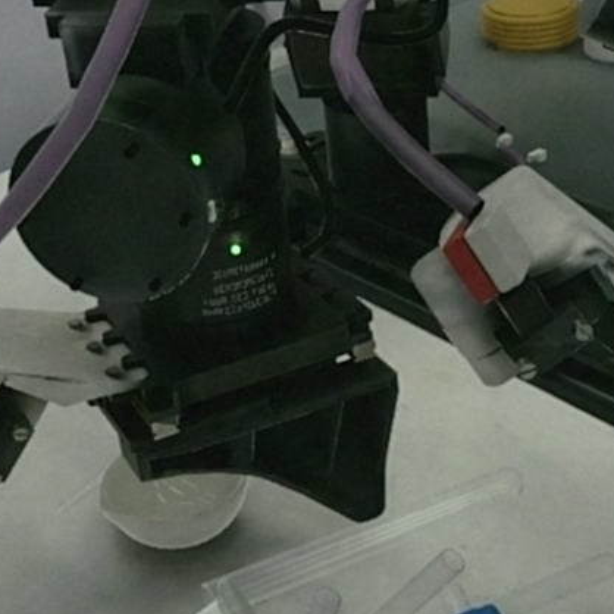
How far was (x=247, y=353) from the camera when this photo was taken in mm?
491

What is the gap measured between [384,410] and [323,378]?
0.028 metres

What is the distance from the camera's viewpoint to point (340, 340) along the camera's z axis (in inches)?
19.74

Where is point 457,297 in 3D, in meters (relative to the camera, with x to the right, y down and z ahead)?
(0.041, -0.003, 0.382)

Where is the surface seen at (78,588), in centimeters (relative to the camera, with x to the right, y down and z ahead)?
(-9.6, 11.9, 60.5)

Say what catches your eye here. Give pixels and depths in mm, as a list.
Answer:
- yellow ribbed cylinder (544,30): 1096 mm
- large clear test tube (272,572): 578 mm

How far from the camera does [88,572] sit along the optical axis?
24.17 inches

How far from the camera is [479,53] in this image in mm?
1119

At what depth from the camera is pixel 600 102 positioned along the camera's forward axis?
1012 millimetres

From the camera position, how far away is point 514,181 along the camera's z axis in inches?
15.67

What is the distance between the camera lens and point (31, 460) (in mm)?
692

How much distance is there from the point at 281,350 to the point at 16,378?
8.8 centimetres

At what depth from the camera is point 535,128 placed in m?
0.981
